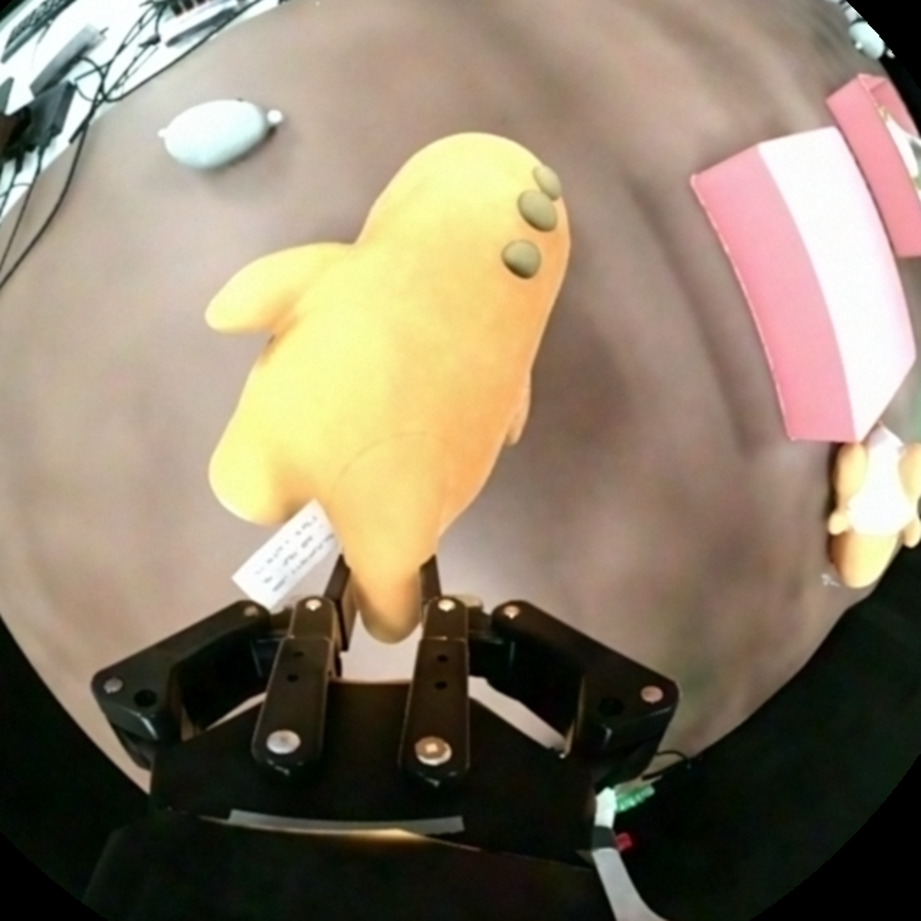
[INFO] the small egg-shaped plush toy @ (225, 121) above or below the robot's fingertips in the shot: above
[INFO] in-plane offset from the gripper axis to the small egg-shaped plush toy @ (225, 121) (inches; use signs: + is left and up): [5.7, 11.6]
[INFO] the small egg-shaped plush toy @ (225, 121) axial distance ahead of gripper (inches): 4.8
